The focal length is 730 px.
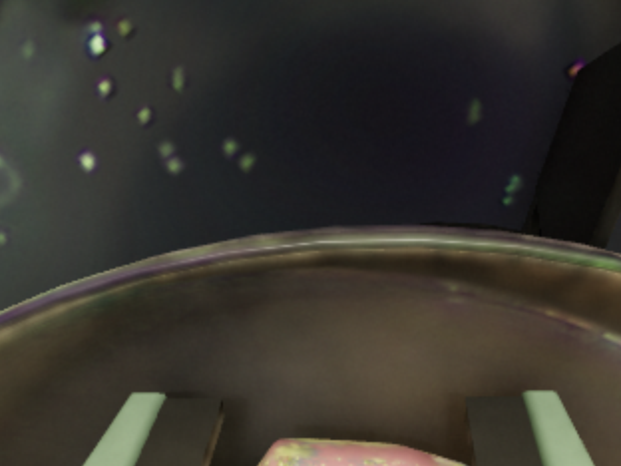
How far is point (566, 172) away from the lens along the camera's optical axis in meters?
0.121

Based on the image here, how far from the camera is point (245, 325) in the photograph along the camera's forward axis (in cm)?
10.9

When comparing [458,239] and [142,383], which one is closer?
[458,239]

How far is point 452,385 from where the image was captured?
112 millimetres

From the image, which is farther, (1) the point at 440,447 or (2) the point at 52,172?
(2) the point at 52,172

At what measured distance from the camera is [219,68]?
136 millimetres

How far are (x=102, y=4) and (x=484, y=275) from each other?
0.083 m

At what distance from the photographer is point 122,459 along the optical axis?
0.281 ft

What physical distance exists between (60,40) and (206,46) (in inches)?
1.02

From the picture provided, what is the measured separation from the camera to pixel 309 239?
6.7 centimetres

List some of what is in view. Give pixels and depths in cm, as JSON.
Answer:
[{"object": "pan support", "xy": [620, 128], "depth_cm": 10.2}]

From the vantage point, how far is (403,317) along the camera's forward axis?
0.351 feet

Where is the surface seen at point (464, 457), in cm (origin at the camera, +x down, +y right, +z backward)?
(3.6, 2.5, -11.7)

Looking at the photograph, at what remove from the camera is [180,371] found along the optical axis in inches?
4.51

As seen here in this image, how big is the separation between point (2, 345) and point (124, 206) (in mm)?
63

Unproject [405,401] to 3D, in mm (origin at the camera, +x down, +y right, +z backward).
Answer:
(26, 15, -113)

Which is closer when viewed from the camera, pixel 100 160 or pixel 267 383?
pixel 267 383
